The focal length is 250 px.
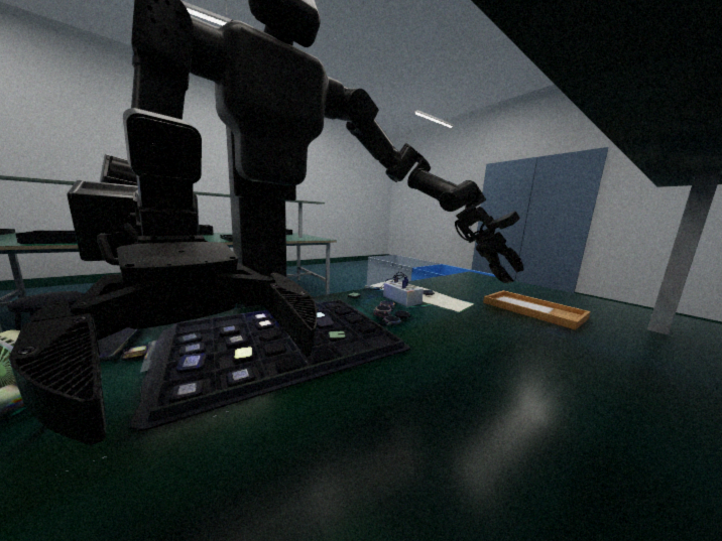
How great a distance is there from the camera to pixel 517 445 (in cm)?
33.9

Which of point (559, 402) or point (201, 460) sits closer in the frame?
point (201, 460)

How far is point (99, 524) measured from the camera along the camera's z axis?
227 mm

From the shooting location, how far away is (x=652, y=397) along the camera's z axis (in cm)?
45.5

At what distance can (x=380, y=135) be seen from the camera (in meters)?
0.858

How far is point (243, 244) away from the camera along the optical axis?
791mm

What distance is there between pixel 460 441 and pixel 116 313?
1.318 feet

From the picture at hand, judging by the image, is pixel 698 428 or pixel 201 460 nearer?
pixel 201 460

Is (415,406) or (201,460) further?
(415,406)

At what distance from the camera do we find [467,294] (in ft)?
3.403

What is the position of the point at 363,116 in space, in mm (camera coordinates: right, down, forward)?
(5, -461, 750)

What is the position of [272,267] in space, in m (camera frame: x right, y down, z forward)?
(-0.309, -0.007, 0.859)

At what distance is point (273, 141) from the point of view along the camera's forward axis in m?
0.636

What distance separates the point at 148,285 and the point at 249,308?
62.4 cm

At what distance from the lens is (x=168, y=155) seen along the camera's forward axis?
8.15 inches

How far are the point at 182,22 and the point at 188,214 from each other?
0.499 metres

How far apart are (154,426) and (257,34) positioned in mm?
762

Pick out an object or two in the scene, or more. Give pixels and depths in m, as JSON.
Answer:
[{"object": "white sheet", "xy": [442, 300], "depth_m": 0.932}, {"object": "black compartment tray", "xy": [349, 350], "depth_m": 0.536}]
